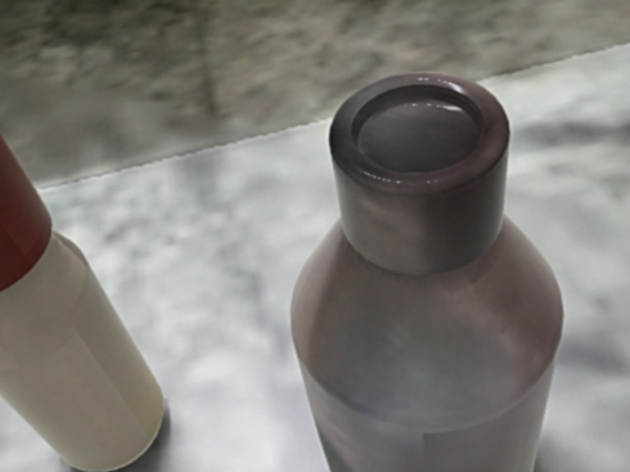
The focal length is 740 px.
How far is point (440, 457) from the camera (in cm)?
17.6
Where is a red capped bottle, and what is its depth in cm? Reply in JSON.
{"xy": [44, 359], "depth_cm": 20.4}
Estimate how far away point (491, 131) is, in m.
0.136
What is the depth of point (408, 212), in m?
0.135
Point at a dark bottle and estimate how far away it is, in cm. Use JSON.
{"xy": [433, 412], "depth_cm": 16.2}
